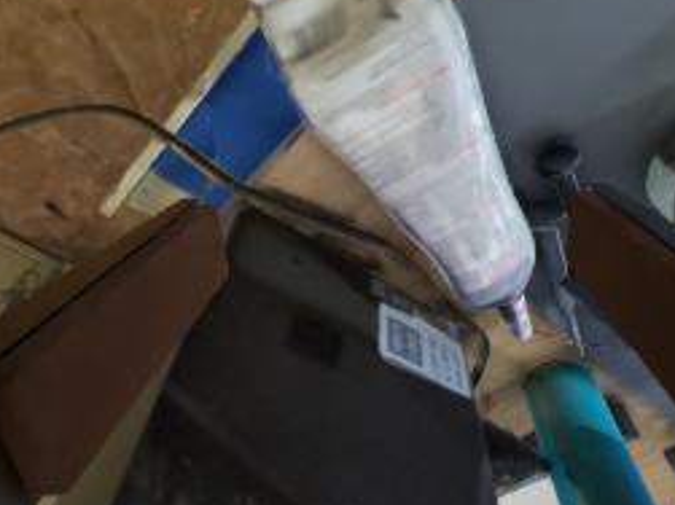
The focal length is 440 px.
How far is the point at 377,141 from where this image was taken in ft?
0.492

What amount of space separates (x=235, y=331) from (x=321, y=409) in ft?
0.118

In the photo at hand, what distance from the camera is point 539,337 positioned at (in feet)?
0.768

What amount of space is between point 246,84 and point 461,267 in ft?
0.521

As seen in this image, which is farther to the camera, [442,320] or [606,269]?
[442,320]

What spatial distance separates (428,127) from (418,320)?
0.323 ft

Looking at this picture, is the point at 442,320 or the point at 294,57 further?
the point at 442,320

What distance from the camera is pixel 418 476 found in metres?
0.149

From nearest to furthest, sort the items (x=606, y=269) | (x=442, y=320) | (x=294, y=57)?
(x=606, y=269) → (x=294, y=57) → (x=442, y=320)

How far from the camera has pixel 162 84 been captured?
0.896 metres

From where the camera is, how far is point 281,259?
0.177 metres

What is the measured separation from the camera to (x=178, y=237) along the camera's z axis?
0.072 meters

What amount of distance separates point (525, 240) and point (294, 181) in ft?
0.310

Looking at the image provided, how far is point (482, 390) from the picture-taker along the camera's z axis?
0.878ft

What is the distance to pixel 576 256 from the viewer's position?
0.243 ft

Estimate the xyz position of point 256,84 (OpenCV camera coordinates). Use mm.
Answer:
(-39, -93, 242)

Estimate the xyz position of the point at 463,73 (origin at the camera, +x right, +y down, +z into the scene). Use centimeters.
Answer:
(4.4, -6.0, 13.7)
